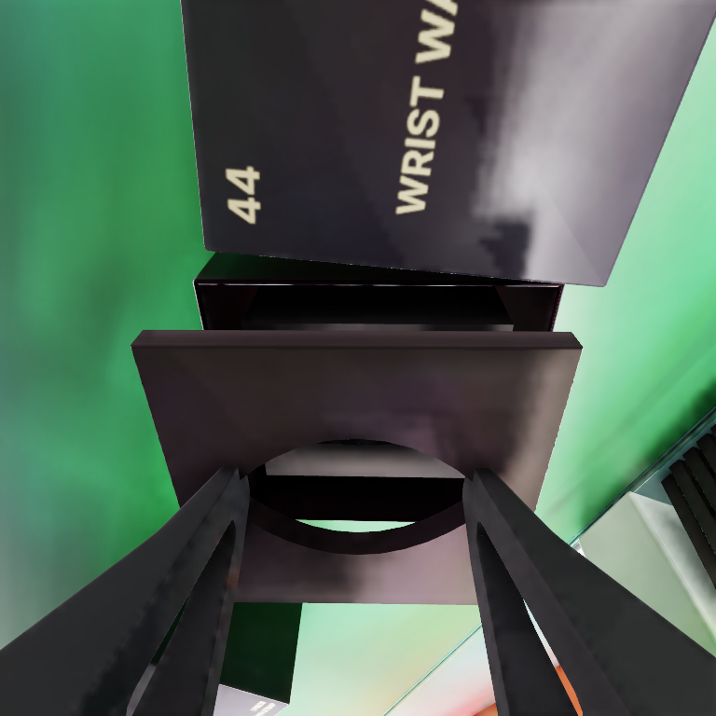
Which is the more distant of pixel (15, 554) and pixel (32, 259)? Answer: pixel (15, 554)
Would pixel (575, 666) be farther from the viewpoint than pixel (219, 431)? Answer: no
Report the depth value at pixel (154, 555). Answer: 7.9 cm
